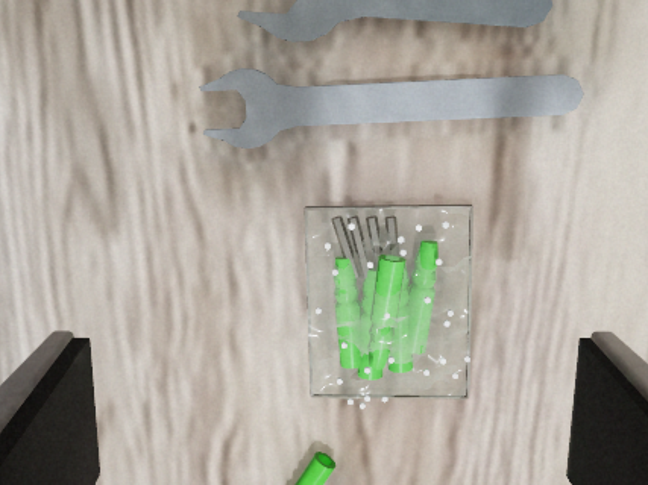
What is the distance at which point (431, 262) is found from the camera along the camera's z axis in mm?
193

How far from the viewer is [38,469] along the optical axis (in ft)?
0.38

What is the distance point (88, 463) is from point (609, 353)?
0.09 metres

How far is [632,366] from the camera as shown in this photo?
5.17 inches

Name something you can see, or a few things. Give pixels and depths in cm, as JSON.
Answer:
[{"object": "green wall plug", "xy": [317, 463], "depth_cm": 20.8}]

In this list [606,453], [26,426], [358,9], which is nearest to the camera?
[26,426]

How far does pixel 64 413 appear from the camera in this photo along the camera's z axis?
0.13m

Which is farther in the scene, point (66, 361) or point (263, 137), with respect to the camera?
point (263, 137)

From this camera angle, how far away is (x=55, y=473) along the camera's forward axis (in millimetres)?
124

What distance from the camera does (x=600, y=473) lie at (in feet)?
0.44

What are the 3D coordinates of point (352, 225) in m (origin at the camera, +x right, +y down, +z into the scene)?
(0.007, -0.004, 0.188)

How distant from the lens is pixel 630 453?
123mm

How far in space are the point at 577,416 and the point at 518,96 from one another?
76 millimetres

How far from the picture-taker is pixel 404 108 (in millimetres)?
188

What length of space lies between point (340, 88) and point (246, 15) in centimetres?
2.7

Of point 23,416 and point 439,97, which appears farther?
point 439,97

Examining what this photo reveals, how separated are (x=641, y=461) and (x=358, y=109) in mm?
102

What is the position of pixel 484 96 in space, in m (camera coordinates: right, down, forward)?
(0.037, -0.034, 0.186)
